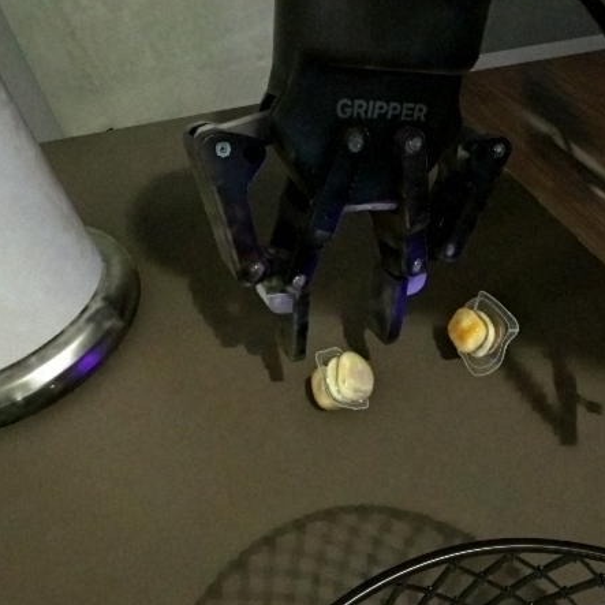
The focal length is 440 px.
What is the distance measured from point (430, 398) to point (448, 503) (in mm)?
55

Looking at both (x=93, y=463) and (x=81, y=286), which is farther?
(x=81, y=286)

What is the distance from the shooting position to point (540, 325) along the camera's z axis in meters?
0.275

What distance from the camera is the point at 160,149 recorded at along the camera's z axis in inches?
17.50

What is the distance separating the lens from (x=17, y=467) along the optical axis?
238 millimetres

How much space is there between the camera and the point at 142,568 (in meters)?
0.204

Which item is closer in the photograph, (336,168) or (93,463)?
(336,168)

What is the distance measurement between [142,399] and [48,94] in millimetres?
977

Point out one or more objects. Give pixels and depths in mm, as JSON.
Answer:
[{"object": "packaged hamburger", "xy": [488, 331], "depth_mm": 237}]

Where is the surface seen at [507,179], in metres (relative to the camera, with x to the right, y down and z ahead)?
(0.175, -0.105, 0.374)

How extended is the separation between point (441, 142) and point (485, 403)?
14.4 centimetres

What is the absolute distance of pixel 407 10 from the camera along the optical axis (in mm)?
124

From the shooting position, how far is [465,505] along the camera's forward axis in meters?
0.211

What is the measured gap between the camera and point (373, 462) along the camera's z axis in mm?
228

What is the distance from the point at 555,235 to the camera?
326 mm

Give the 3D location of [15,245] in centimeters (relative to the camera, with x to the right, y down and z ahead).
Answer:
(-14.3, -2.9, 21.9)

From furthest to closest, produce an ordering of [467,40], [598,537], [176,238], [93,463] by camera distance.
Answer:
[176,238] > [93,463] > [598,537] > [467,40]

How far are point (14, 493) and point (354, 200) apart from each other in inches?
8.86
